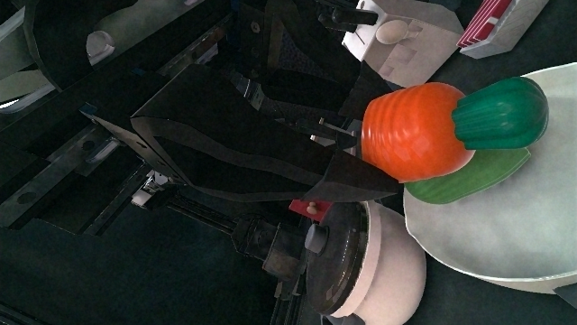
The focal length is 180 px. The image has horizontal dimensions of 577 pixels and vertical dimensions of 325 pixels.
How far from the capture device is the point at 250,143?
0.05m

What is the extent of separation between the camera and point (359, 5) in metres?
0.23

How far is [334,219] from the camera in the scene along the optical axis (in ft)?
0.58

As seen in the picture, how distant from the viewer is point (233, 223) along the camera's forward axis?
494 millimetres

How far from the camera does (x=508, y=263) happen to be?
0.308ft

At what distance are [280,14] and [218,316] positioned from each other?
0.66 meters

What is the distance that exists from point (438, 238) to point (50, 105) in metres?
0.20

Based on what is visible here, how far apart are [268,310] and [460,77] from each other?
2.225ft

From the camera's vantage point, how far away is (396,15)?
0.20 meters

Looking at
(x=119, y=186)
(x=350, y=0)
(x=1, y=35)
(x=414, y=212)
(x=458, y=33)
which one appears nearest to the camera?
(x=1, y=35)

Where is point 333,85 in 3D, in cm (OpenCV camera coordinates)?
(2.5, -4.4, 10.0)

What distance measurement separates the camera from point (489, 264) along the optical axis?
0.10 meters

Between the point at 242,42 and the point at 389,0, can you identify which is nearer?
the point at 242,42

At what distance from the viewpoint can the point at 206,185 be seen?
73 millimetres

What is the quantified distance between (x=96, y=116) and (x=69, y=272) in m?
0.74

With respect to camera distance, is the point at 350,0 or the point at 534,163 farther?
the point at 350,0

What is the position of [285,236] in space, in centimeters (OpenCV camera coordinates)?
(-0.8, 18.8, 45.1)

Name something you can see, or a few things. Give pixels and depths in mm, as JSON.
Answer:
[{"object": "black handled knife", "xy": [352, 13], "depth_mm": 193}, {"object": "pink striped block", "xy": [512, 17], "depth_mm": 140}, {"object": "dark lid", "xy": [327, 274], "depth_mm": 141}]
